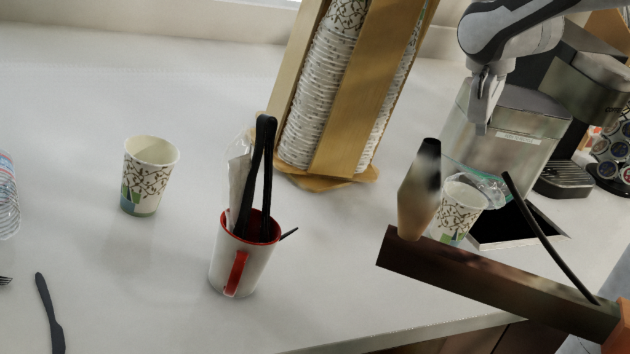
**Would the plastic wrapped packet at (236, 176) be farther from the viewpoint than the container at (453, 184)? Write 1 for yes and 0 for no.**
0

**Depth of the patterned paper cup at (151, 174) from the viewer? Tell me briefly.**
3.7 ft, roughly.

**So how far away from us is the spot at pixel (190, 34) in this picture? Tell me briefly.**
Depth: 6.1 ft.

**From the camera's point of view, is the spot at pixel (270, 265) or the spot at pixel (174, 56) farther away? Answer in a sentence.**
The farther one is the spot at pixel (174, 56).

